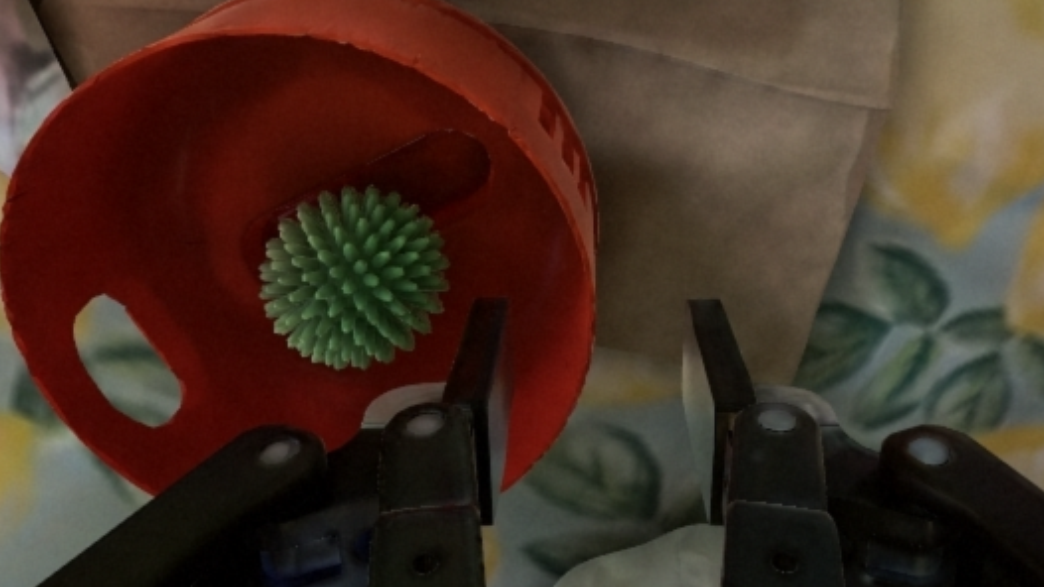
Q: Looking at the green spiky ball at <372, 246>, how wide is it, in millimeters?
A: It measures about 41mm.
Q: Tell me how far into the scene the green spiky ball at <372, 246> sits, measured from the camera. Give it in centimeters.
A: About 18.6cm from the camera.
